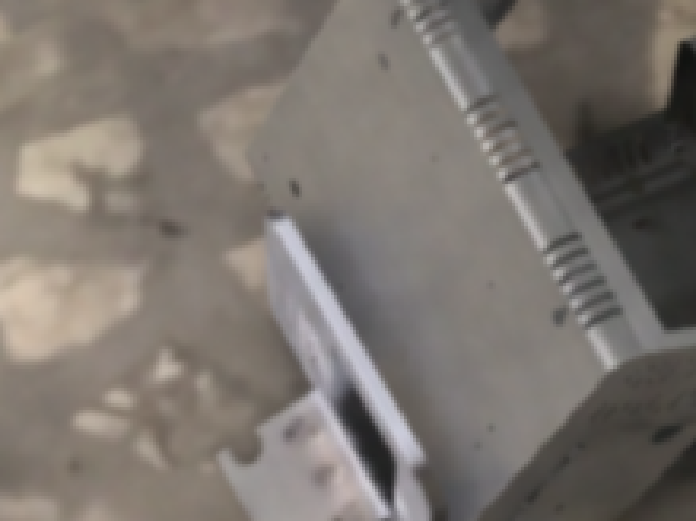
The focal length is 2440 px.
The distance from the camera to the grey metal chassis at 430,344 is 1209 mm.
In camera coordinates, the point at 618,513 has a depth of 1274 mm.
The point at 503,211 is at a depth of 1152 mm.
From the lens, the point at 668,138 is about 1396 mm away.
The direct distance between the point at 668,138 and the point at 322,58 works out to 239 mm.
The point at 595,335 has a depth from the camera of 1110 mm.
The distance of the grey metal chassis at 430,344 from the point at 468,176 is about 92 mm.
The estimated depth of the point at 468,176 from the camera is 1170 mm.
